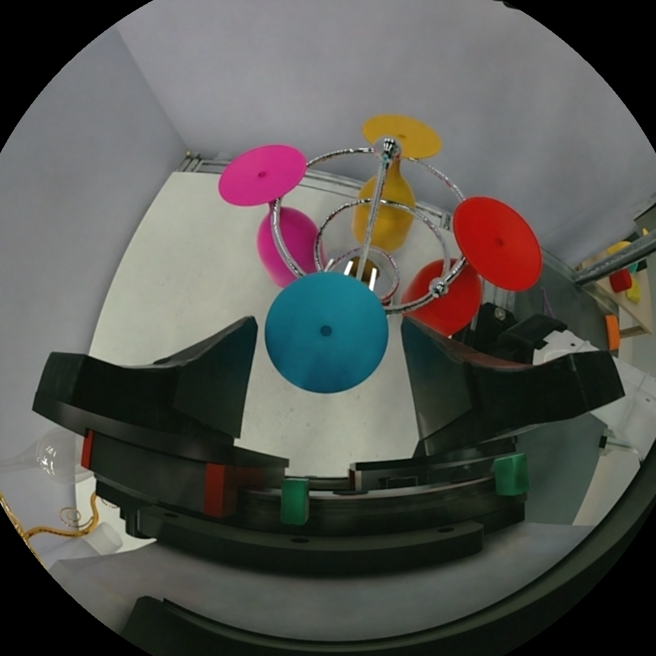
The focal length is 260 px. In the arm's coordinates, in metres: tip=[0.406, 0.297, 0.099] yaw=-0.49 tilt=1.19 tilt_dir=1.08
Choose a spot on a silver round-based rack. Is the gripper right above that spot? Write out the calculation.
Silver round-based rack: pixel (385, 145)
Going straight down, the gripper lands at: (327, 318)
Gap right in the picture: about 0.030 m
Gap up in the picture: about 0.067 m
Picture right, in the arm's axes = (cos(yaw), sin(yaw)) = (cos(-0.49), sin(-0.49)) = (0.882, -0.471)
Picture up, in the arm's axes = (-sin(yaw), cos(yaw)) = (0.471, 0.882)
Move = gap right * picture right + gap up * picture up = 0.030 * (0.882, -0.471) + 0.067 * (0.471, 0.882) = (0.058, 0.045) m
New position = tip + move = (0.406, 0.297) + (0.058, 0.045) = (0.464, 0.342) m
Distance to move = sqrt(0.058^2 + 0.045^2) = 0.073 m
Lined up (within 0.02 m)? 0.073 >= 0.02, so no
